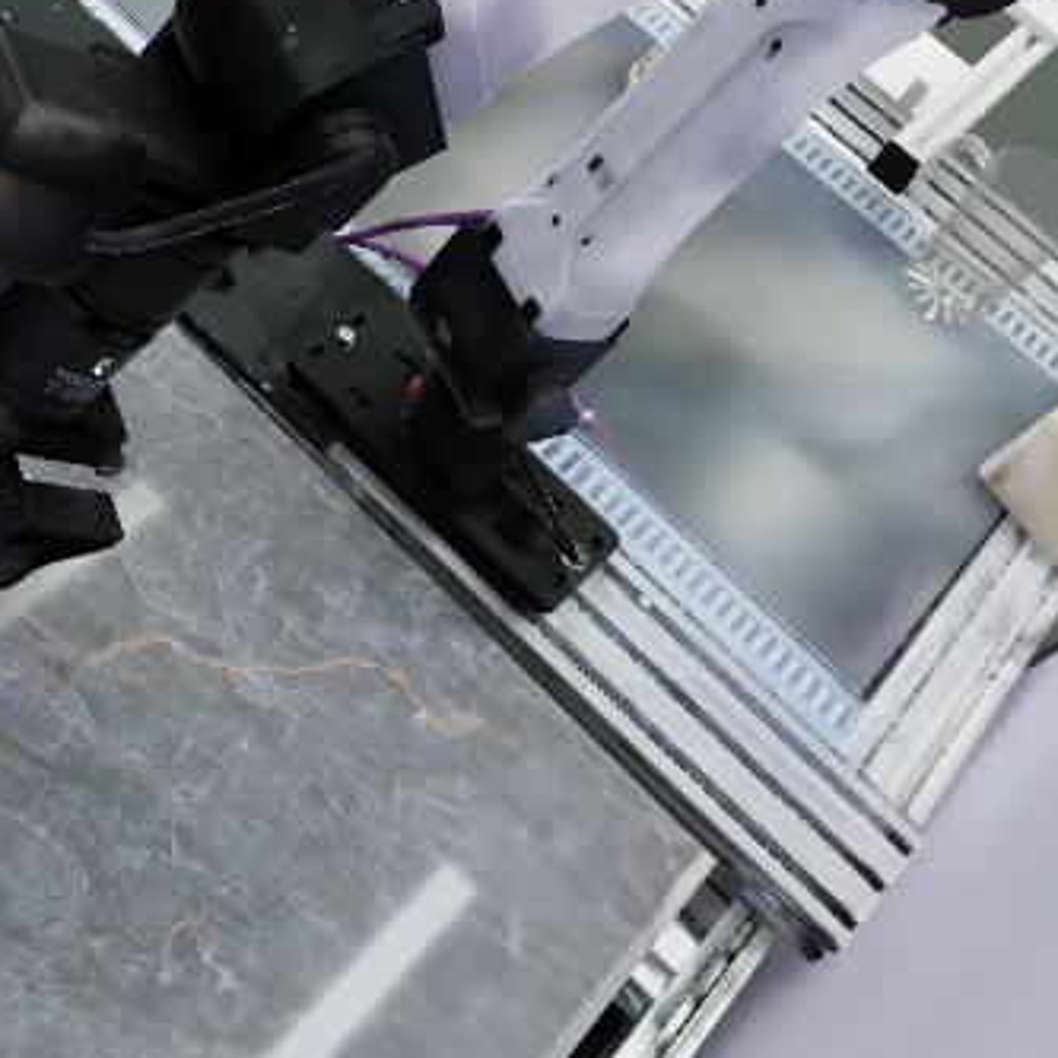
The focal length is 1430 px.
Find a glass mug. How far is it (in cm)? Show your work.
Pixel: (964, 268)
Endpoints: (926, 156), (1025, 278)
Span in the image = sqrt((1025 - 926)^2 + (278 - 156)^2) = 157 px
Physical span: about 10.6 cm
Depth = focal length * physical span / span in the image = 1430 * 10.6 / 157 = 96.5 cm
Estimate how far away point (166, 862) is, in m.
0.63
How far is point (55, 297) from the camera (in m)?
0.48
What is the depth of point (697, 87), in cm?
55.1
